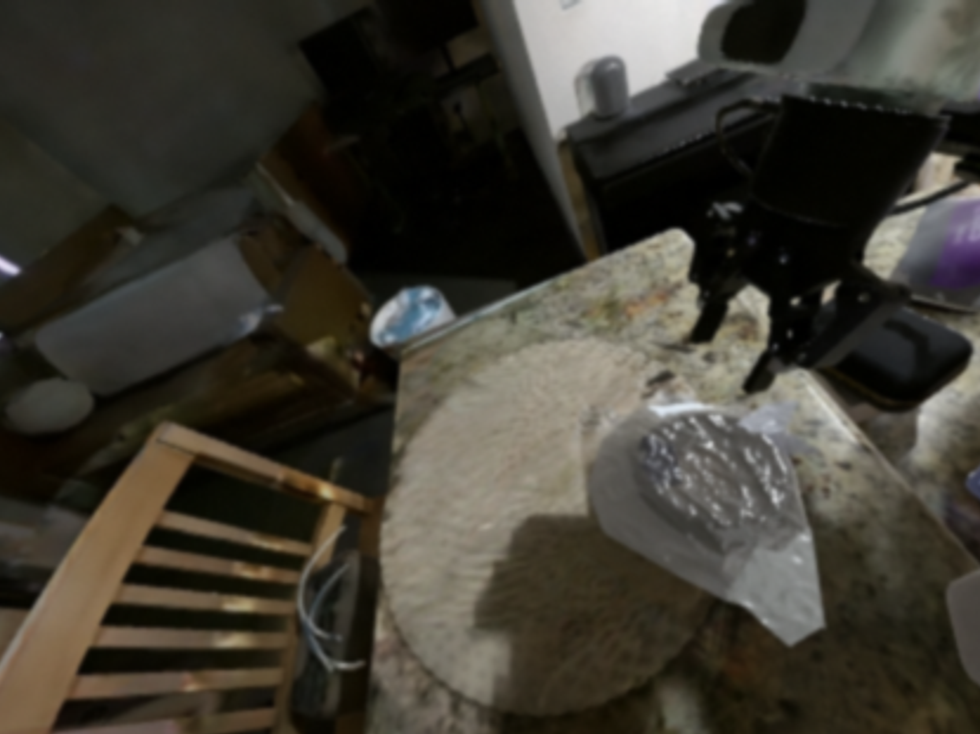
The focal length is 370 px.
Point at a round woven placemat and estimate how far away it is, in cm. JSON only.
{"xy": [593, 628], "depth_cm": 30.0}
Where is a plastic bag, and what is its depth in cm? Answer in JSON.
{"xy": [737, 539], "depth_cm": 28.2}
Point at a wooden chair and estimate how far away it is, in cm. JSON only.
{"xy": [22, 721], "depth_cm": 35.1}
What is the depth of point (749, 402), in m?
0.376
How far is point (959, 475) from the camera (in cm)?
38.1
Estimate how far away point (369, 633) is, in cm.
55.1
